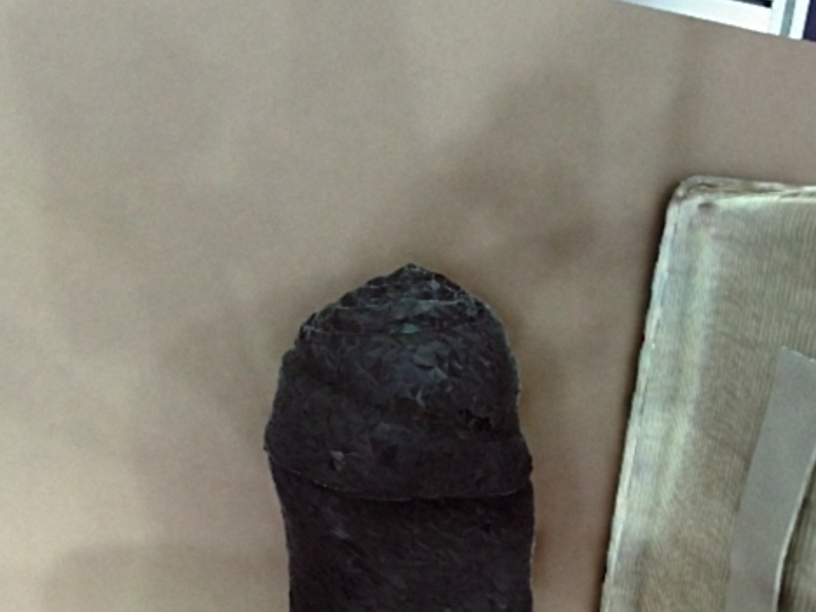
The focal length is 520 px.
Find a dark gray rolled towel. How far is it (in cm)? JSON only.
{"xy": [450, 527], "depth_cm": 13.6}
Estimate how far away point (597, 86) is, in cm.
19.6
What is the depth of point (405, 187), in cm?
18.8
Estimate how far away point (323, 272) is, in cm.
18.7
